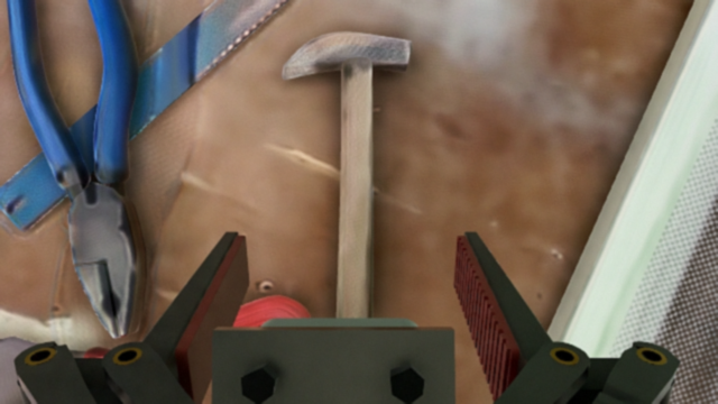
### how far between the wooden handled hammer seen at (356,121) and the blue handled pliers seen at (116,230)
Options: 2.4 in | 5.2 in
5.2 in

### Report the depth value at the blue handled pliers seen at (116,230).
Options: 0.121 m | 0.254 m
0.254 m

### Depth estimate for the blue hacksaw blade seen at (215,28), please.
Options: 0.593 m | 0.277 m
0.277 m

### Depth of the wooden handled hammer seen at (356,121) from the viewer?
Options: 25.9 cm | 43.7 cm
25.9 cm

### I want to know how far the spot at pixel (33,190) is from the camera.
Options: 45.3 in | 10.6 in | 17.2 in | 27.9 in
10.6 in

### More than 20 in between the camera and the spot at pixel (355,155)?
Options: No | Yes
No

